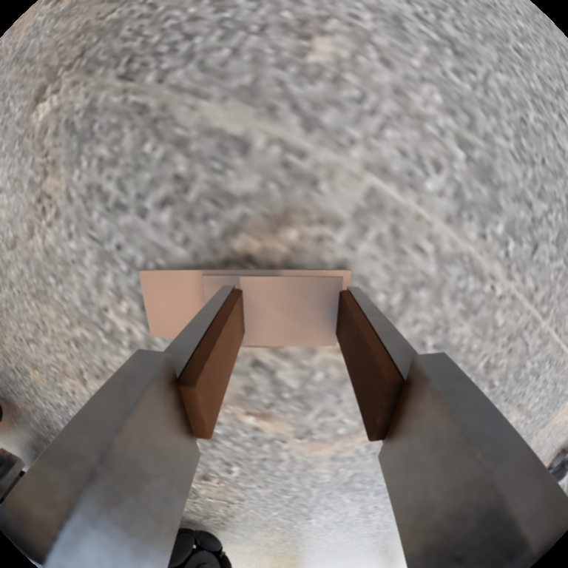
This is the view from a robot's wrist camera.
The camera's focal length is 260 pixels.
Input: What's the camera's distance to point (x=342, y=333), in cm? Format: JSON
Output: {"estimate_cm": 7.2}
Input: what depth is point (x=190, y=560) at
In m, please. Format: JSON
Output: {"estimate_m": 0.130}
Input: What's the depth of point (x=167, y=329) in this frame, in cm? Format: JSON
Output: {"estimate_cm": 10.3}
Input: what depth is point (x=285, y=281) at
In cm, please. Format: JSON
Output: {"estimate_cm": 7.8}
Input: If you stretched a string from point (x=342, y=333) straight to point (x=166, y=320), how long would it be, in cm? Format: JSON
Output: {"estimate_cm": 7.3}
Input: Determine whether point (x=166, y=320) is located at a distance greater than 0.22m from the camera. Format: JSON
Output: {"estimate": false}
